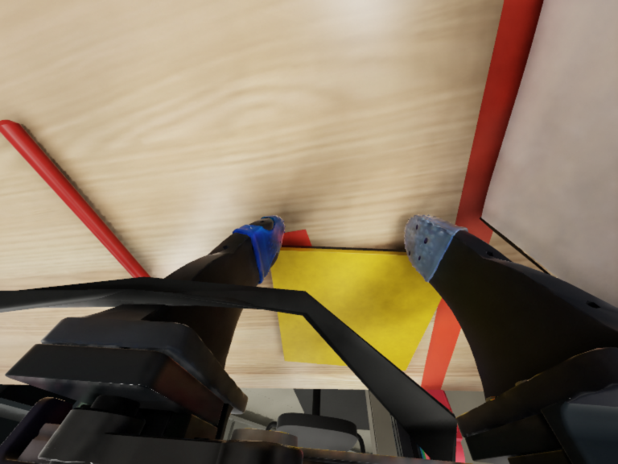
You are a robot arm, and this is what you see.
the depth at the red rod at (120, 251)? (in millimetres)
136 millimeters.

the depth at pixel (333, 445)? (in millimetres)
1285 millimeters.

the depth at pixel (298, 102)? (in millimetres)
91 millimeters.

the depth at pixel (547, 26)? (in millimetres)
68 millimeters.

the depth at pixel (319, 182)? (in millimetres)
109 millimeters.

